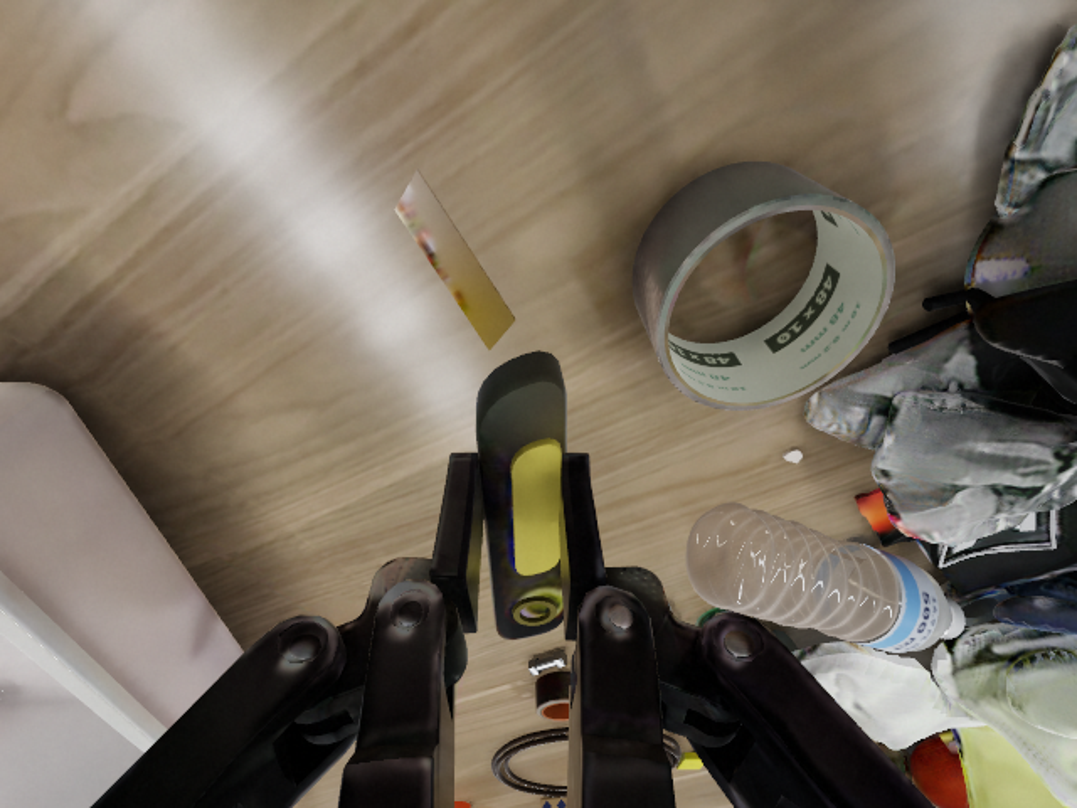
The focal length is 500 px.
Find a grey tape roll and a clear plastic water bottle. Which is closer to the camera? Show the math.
Grey tape roll: at (793, 347), depth ~ 21.4 cm
Clear plastic water bottle: at (896, 605), depth ~ 29.2 cm
Compare the depths: 21.4 < 29.2
Closer to the camera: grey tape roll
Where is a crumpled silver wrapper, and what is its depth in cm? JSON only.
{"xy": [944, 443], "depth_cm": 22.9}
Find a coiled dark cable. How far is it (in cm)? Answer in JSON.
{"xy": [512, 753], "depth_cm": 52.9}
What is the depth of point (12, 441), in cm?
20.8
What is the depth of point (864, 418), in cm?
25.3
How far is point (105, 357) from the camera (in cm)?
23.1
